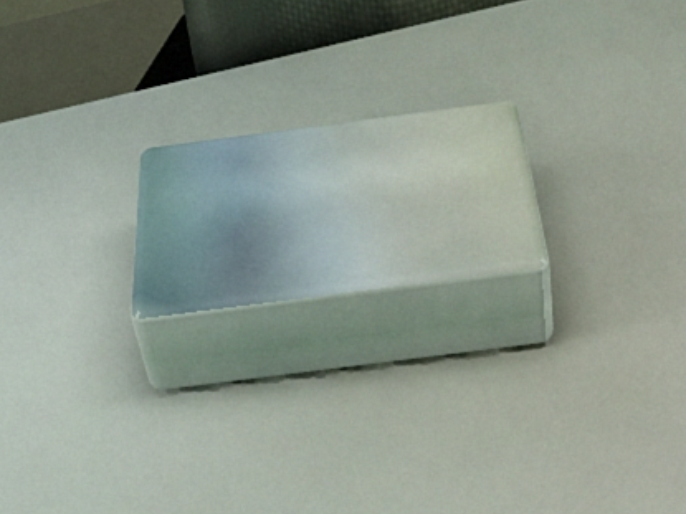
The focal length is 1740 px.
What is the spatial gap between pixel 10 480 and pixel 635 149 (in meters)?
0.234

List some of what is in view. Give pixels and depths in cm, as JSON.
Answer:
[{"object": "flat white box", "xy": [304, 288], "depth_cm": 50.7}]

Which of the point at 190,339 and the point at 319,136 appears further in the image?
the point at 319,136

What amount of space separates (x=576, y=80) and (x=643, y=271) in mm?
101

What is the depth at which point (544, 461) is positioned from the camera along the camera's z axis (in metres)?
0.493

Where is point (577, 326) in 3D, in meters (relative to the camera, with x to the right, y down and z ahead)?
(0.071, 0.021, 0.530)

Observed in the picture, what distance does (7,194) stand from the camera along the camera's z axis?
61.0 cm

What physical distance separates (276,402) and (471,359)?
60 millimetres

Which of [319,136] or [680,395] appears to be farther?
[319,136]

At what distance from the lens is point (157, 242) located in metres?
0.530

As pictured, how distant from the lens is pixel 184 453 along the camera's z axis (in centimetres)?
51.2

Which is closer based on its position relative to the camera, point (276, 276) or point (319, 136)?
point (276, 276)

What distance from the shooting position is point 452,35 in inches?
25.46

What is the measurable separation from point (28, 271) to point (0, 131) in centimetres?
8.0

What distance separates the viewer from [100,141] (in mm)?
626

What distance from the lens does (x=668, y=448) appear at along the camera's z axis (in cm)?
49.2

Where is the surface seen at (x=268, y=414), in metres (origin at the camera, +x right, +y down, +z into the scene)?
(-0.022, 0.047, 0.519)

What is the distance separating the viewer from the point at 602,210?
1.860 ft
